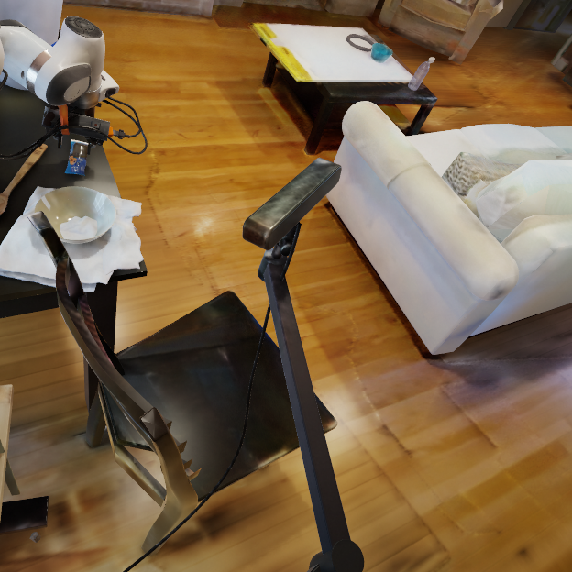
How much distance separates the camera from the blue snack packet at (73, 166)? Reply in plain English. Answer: The estimated depth of the blue snack packet at (73, 166) from the camera is 1201 millimetres.
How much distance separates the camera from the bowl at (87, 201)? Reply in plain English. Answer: The estimated depth of the bowl at (87, 201) from the camera is 1089 millimetres.
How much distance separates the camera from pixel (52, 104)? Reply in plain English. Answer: The estimated depth of pixel (52, 104) from the camera is 899 millimetres.
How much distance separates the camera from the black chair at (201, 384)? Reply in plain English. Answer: The estimated depth of the black chair at (201, 384) from the camera is 1293 millimetres.
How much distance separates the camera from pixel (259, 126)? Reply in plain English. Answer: The estimated depth of pixel (259, 126) from the camera is 2927 millimetres.
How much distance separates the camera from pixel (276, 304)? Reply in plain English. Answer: The estimated depth of pixel (276, 304) from the camera is 570 millimetres.
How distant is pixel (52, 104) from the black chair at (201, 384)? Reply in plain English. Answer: The real-world distance between the black chair at (201, 384) and pixel (52, 104) is approximately 764 millimetres.
